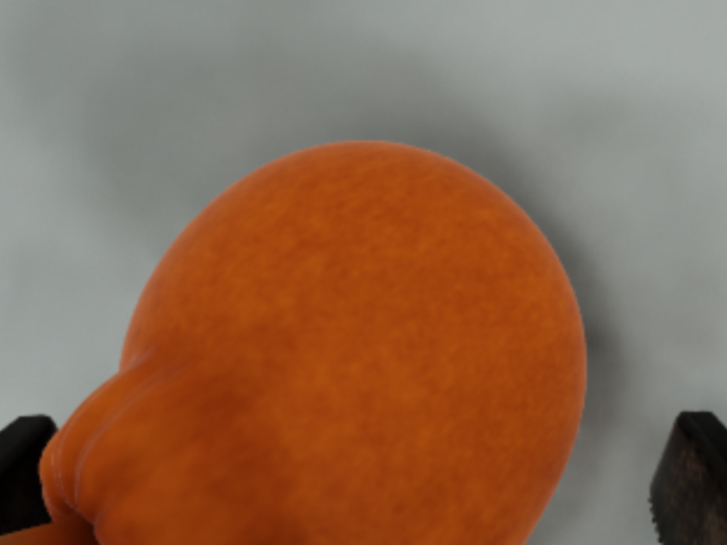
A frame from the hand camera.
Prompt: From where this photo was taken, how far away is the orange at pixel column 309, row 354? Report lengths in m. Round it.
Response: 0.07 m

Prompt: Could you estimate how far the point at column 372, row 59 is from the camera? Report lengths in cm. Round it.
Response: 13 cm

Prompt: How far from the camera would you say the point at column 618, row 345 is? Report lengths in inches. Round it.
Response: 5 in

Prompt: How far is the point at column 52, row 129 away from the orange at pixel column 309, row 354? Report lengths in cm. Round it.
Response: 14 cm

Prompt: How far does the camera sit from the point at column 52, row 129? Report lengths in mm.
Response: 178 mm

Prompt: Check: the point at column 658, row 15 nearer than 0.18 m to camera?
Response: yep

